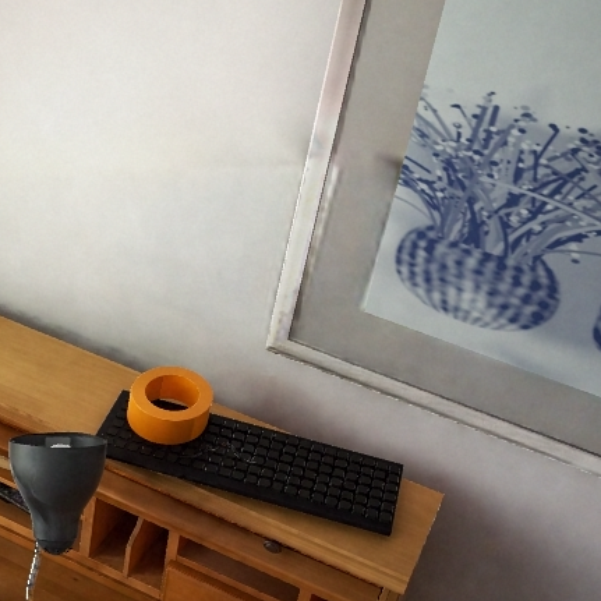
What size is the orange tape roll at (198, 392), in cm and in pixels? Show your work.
Real size ~ 11.4 cm
Edge pixels: (129, 398), (209, 411)
Size in the image = sqrt((209 - 129)**2 + (411 - 398)**2) = 81 px
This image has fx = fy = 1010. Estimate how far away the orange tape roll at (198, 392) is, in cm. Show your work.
Depth = focal length * real size / size in the image = 1010 * 11.4 / 81 = 142.1 cm
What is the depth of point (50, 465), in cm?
125.9
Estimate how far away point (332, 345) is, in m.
1.48
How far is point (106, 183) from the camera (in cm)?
153.8
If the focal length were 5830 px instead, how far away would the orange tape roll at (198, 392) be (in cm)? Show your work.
Depth = focal length * real size / size in the image = 5830 * 11.4 / 81 = 820.5 cm
